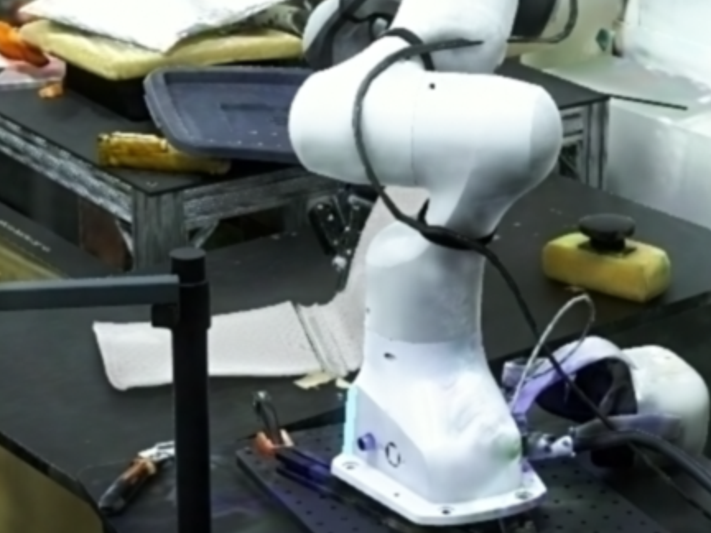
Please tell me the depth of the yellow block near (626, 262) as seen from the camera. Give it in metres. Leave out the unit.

2.89

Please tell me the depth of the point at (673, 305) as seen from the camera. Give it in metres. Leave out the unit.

2.90

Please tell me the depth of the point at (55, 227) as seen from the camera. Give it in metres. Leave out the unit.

4.61

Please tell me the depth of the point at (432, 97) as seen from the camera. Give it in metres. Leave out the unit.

2.19

